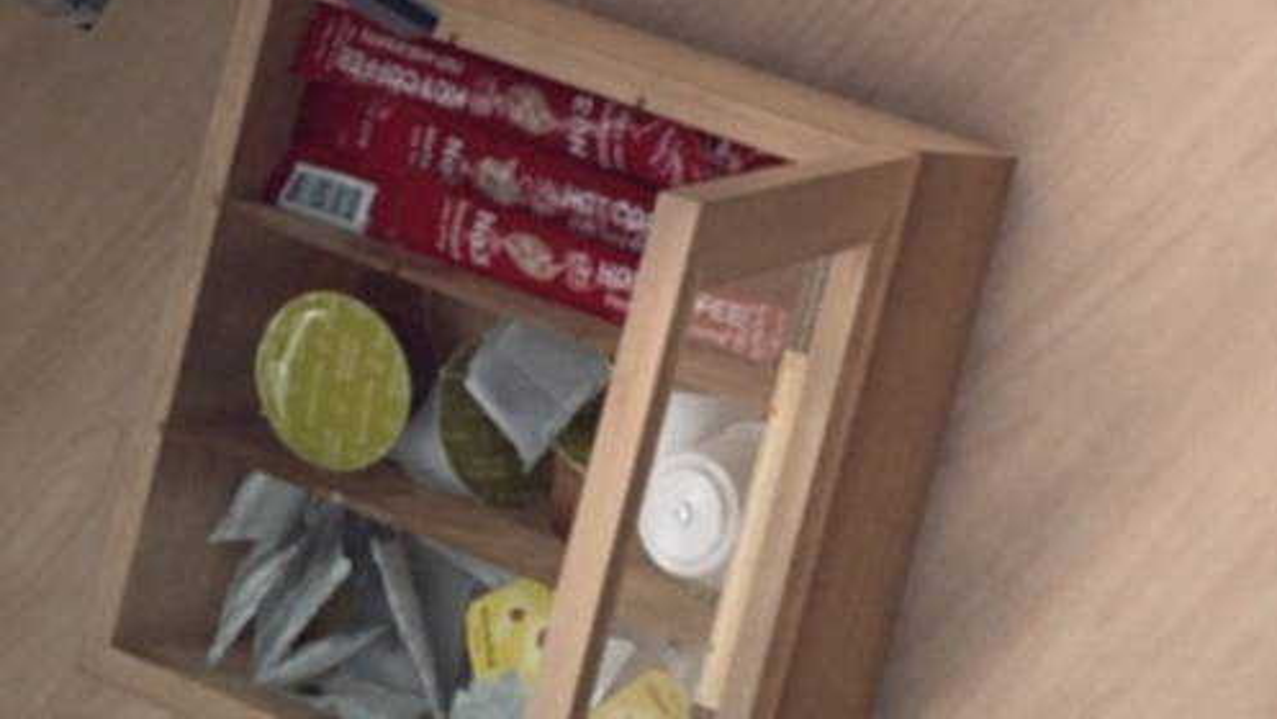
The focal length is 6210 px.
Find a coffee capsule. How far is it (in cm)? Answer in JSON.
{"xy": [348, 396], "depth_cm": 182.6}
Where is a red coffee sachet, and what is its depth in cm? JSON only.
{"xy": [420, 199], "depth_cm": 181.5}
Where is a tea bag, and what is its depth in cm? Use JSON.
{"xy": [414, 643], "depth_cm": 183.2}
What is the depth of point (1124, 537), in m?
1.766
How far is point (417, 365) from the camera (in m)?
1.832
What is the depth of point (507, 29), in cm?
179.4
